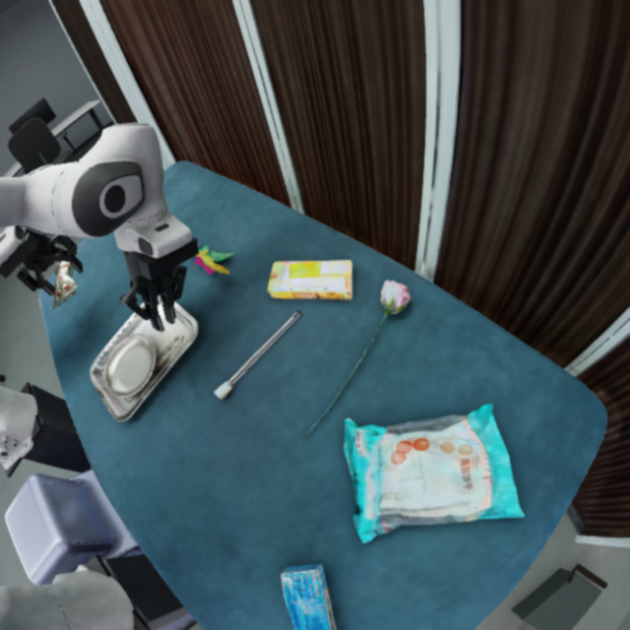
| nearest to cam (the pink rose at pixel (390, 296)|the yellow packet at pixel (289, 275)) | pink rose |
| the blue box at pixel (302, 597) camera range (centimetres) | 28 |
| farther from camera (the stick at pixel (254, 356) vs point (153, 163)) | stick at pixel (254, 356) |
